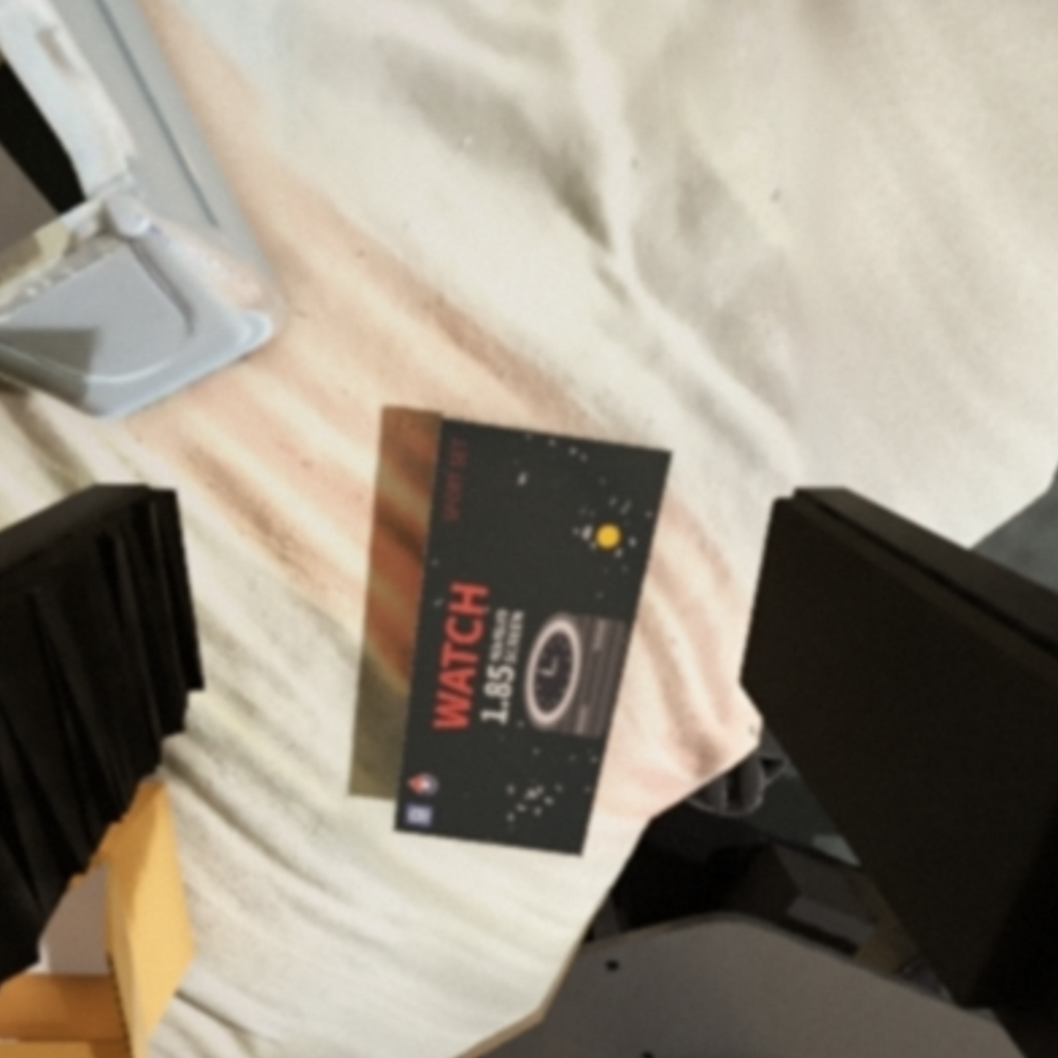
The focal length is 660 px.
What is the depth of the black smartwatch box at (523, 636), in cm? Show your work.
Actual size ≈ 9.4 cm
Edge pixels: (415, 621), (628, 652)
Size in the image = √((628 − 415)² + (652 − 621)²) = 215 px
Depth = focal length × actual size ÷ size in the image = 660 × 9.4 ÷ 215 = 28.9 cm
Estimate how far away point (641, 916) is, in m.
0.733
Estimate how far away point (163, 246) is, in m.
0.208
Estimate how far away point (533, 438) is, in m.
0.264
